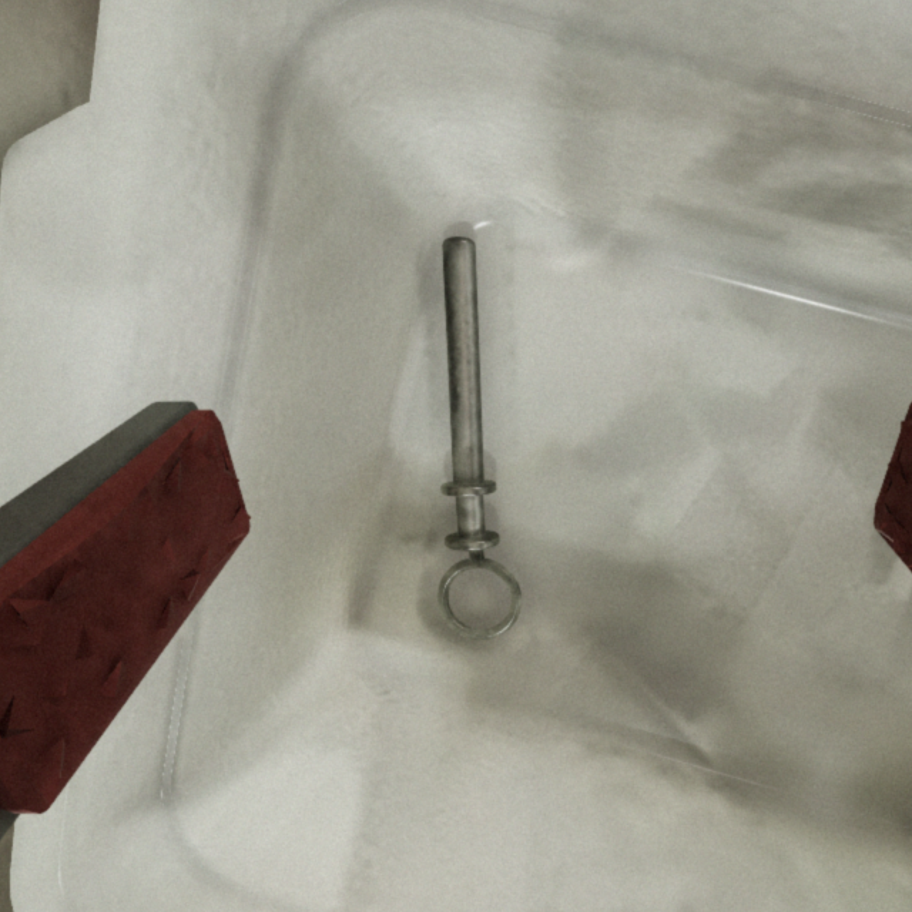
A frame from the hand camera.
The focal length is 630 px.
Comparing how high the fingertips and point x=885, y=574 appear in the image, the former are higher.
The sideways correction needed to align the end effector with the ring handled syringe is 1.0 inches to the left.
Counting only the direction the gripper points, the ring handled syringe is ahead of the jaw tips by 3.9 inches.
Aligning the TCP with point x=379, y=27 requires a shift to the left.
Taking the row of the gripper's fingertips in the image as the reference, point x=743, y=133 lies above it.
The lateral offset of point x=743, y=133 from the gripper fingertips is 1.4 inches to the right.
